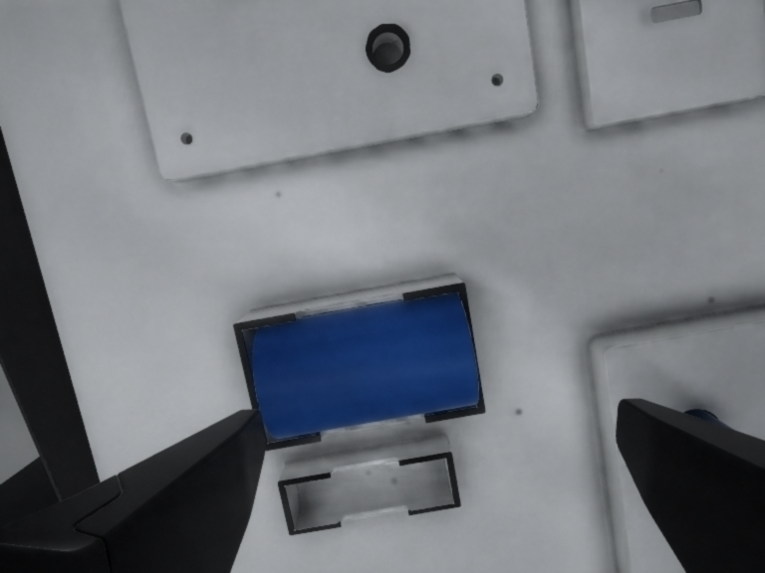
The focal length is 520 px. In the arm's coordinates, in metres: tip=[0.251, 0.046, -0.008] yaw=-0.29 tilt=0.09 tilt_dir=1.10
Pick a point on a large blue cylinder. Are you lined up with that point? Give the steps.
Large blue cylinder: at (329, 377)
Spot straight below the gripper: (428, 387)
Gap right in the picture ~ -0.026 m
Gap up in the picture ~ 0.004 m
Picture right, in the arm's axes = (cos(yaw), sin(yaw)) = (cos(-0.29), sin(-0.29)) = (0.958, -0.286)
Picture up, in the arm's axes = (-sin(yaw), cos(yaw)) = (0.286, 0.958)
Move = gap right * picture right + gap up * picture up = -0.026 * (0.958, -0.286) + 0.004 * (0.286, 0.958) = (-0.024, 0.011) m
Target = tip + move = (0.251, 0.046) + (-0.024, 0.011) = (0.227, 0.057) m
Distance to move = sqrt((-0.024)**2 + 0.011**2) = 0.026 m
Lined up (within 0.02 m)? 0.026 >= 0.02, so no
